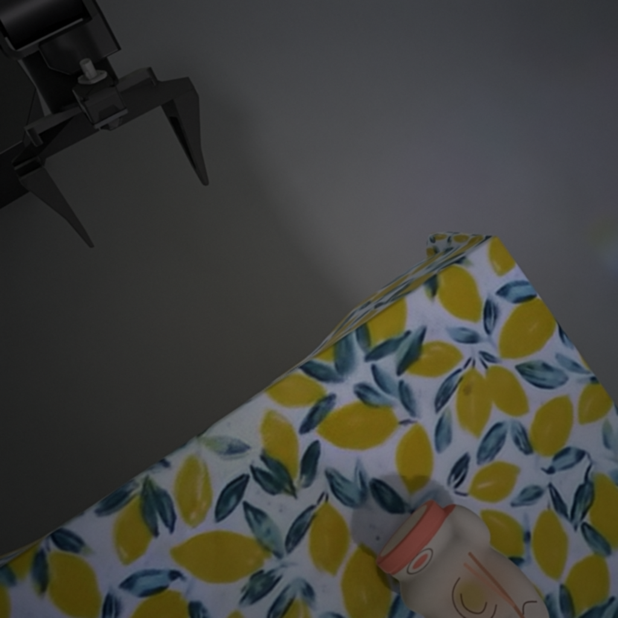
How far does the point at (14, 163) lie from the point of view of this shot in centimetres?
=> 72.3 centimeters.
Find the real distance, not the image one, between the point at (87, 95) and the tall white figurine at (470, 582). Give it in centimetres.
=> The distance is about 52.2 centimeters.
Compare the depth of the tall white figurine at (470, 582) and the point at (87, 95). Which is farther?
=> The tall white figurine at (470, 582) is the more distant one.
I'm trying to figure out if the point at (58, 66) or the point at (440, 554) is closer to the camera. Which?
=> The point at (58, 66) is nearer.
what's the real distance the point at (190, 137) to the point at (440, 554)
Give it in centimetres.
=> I get 41.9 centimeters.
